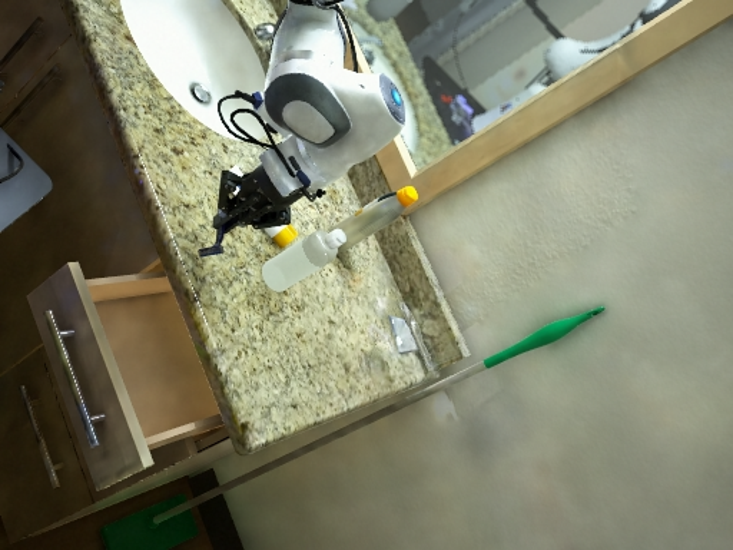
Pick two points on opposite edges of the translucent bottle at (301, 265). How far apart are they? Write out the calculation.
Physical size ≈ 5.6 cm
Opposite edges: (289, 246), (308, 276)
Size in pixels = √((308 - 289)² + (276 - 246)²) = 36 px
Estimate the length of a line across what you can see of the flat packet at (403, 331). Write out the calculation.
Physical size ≈ 7.2 cm
Opposite edges: (399, 317), (409, 352)
Size in pixels = √((409 - 399)² + (352 - 317)²) = 36 px
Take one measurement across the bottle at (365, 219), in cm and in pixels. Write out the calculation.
Physical size ≈ 5.3 cm
Opposite edges: (359, 209), (374, 233)
Size in pixels = √((374 - 359)² + (233 - 209)²) = 28 px
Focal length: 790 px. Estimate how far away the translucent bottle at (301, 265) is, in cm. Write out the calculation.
Depth = focal length × physical size / size in pixels = 790 × 5.6 / 36 = 122.9 cm
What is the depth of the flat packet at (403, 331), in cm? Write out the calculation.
Depth = focal length × physical size / size in pixels = 790 × 7.2 / 36 = 158.0 cm
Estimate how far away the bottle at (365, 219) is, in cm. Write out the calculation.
Depth = focal length × physical size / size in pixels = 790 × 5.3 / 28 = 149.5 cm
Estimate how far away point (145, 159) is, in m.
1.224
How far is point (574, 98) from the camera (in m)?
1.377
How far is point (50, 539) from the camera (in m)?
1.712
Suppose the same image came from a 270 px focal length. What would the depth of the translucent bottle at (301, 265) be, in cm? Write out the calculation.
Depth = focal length × physical size / size in pixels = 270 × 5.6 / 36 = 42.0 cm
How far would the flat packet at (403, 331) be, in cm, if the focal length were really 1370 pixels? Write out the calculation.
Depth = focal length × physical size / size in pixels = 1370 × 7.2 / 36 = 274.0 cm
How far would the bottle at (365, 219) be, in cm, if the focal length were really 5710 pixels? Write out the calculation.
Depth = focal length × physical size / size in pixels = 5710 × 5.3 / 28 = 1080.8 cm
